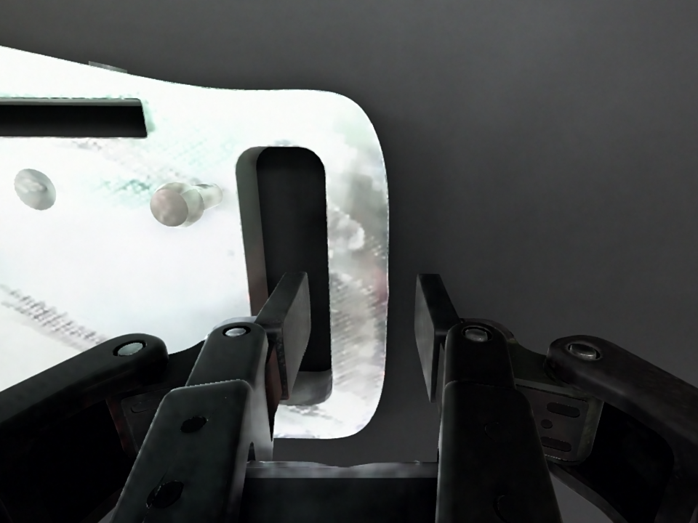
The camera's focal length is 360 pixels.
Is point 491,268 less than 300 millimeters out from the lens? Yep.
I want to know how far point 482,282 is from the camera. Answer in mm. ~143 millimeters.
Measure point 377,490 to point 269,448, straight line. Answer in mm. ~34 millimeters.
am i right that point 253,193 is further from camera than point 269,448 Yep.
